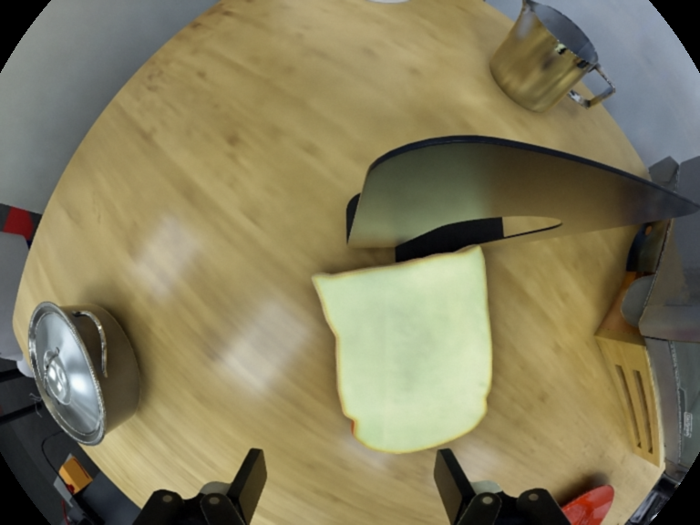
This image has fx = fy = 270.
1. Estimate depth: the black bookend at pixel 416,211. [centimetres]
~7.0 centimetres.
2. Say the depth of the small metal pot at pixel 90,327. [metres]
~0.135 metres.
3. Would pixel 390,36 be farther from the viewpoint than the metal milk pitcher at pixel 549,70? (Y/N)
Y.
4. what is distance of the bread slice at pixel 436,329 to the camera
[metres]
~0.156 metres.
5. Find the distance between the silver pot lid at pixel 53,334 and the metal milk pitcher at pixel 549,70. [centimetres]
~43.8 centimetres.
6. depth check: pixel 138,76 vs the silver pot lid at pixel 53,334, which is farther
Pixel 138,76.
